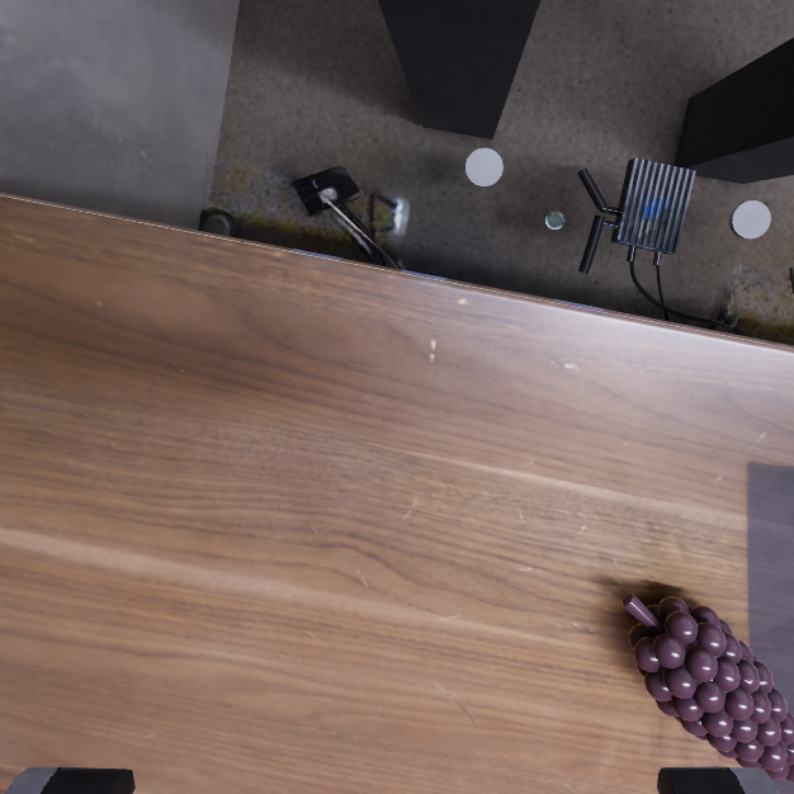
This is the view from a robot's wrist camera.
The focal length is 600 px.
What's the approach-axis offset to the toy grapes at column 707, row 694 from the fingertips, in m? Tell me briefly.
Answer: Close to 0.204 metres.
Need the left-right offset of the toy grapes at column 707, row 694 wrt the fingertips. Report lengths in m. Tell me briefly.
Answer: Close to 0.152 metres right.
How far off are the gripper fingertips from the spot at column 232, row 712, in m? Tell me briefly.
Answer: Around 0.396 metres, I'd say.
Quick sanity check: is the spot at column 378, row 689 closer than 0.18 metres to the end effector tips? (yes/no)
Answer: no
Find the left/right offset of the spot at column 104, row 617 relative to the tips of the gripper. Report lengths in m. Tell me briefly.
Answer: Something like 0.217 metres left.
How far does the hand have to reach forward to get level with the spot at column 104, row 617, in m? Tell me briefly.
Answer: About 0.278 metres along the axis.
